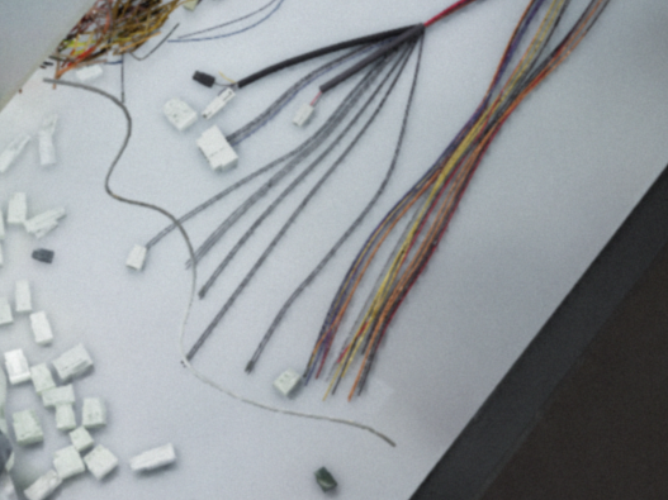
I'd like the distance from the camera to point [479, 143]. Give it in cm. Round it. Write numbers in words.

two hundred fifty-six centimetres

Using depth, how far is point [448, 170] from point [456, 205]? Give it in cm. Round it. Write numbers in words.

three centimetres

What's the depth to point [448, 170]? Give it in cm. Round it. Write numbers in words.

two hundred fifty-five centimetres

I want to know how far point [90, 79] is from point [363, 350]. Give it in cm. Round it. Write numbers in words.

thirty-two centimetres

